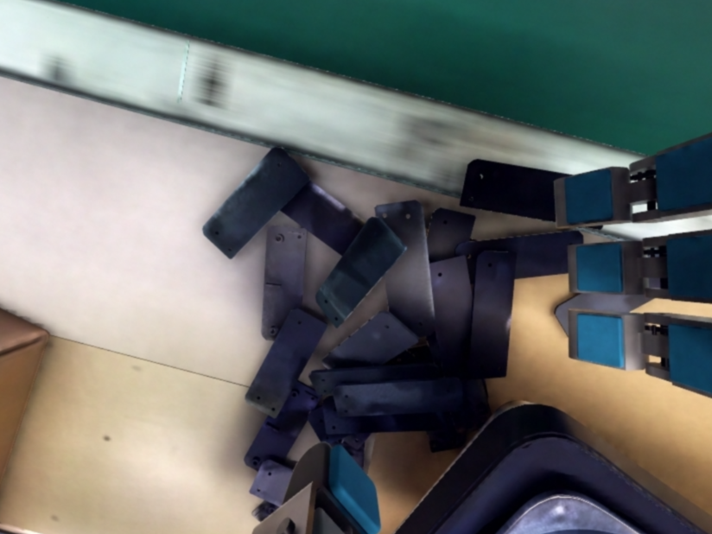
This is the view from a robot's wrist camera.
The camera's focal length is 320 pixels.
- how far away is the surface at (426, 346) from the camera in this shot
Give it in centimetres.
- Approximately 22.4 cm.
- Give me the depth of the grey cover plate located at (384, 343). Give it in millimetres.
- The camera is 194 mm from the grey cover plate located at (384, 343).
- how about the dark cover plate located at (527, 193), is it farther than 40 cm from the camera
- no
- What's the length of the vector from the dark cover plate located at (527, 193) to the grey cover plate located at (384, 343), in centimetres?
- Just about 12.3 cm.
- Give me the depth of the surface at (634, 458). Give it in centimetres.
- Close to 22.2 cm.
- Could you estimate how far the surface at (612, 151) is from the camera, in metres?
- Roughly 0.171 m from the viewpoint.
